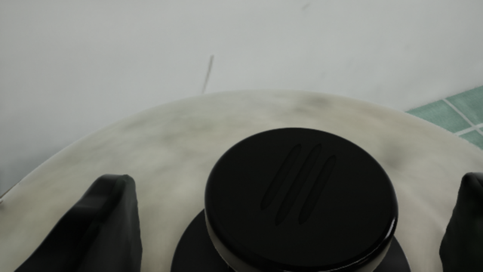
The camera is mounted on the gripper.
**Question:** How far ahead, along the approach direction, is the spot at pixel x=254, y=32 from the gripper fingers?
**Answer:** About 0.212 m, forward only.

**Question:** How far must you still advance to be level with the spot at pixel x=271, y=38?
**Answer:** Looks like 0.218 m.

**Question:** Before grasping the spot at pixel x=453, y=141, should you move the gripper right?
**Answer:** Yes.

